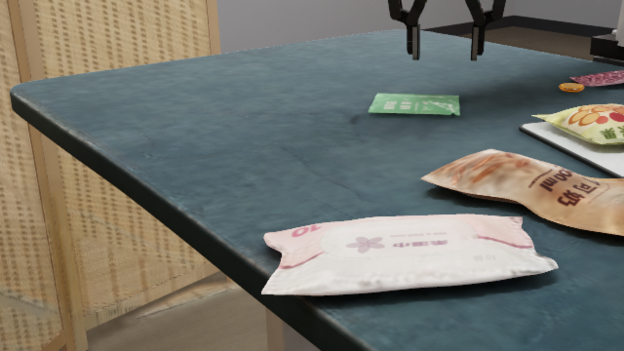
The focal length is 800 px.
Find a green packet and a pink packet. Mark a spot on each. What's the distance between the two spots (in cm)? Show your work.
Green packet: at (385, 99), depth: about 93.8 cm
Pink packet: at (607, 78), depth: about 102.1 cm
Difference across the image: about 29.3 cm
Depth difference = 102.1 - 93.8 = 8.3 cm
Total distance = sqrt(difference across the image^2 + depth difference^2) = sqrt(29.3^2 + 8.3^2) = 30.5 cm
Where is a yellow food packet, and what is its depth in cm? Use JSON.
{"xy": [587, 119], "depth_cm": 75.7}
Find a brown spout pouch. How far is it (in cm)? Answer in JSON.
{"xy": [606, 214], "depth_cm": 57.5}
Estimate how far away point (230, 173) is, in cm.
72.1
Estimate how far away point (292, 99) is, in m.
0.97
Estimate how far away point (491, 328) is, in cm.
45.5
